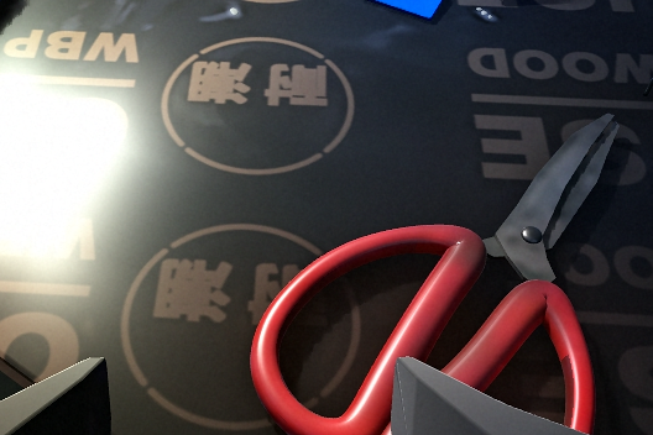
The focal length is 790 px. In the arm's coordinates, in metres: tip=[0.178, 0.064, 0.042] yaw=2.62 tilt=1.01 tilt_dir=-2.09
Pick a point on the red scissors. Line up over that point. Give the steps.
Red scissors: at (531, 235)
Where the gripper would land: below the image
Error right in the image ≈ 0.078 m
Error up in the image ≈ 0.073 m
Image right, in the arm's axes = (cos(yaw), sin(yaw)) = (cos(2.62), sin(2.62)) = (-0.867, 0.498)
Image up, in the arm's axes = (-sin(yaw), cos(yaw)) = (-0.498, -0.867)
Move = error right × image right + error up × image up = 0.078 × (-0.867, 0.498) + 0.073 × (-0.498, -0.867) = (-0.104, -0.024) m
Target = tip + move = (0.178, 0.064) + (-0.104, -0.024) = (0.074, 0.040) m
Length of the move = √((-0.104)² + (-0.024)²) = 0.107 m
Already lined up (within 0.02 m)? 0.107 ≥ 0.02, so no
